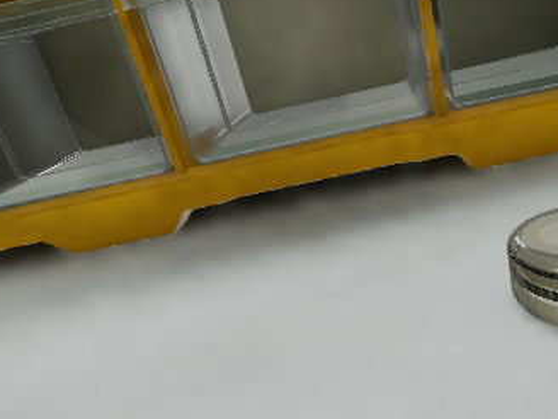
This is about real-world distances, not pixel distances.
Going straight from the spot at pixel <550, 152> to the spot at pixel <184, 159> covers 0.164 m.
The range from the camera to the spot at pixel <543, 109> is 0.216 m.
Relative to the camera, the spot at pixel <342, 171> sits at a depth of 0.242 m.
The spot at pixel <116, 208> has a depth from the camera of 0.259 m.
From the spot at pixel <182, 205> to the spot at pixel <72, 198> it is 0.053 m.
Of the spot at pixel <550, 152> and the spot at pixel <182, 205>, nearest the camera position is the spot at pixel <550, 152>.
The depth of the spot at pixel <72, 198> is 0.269 m.
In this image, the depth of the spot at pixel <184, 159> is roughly 0.260 m.
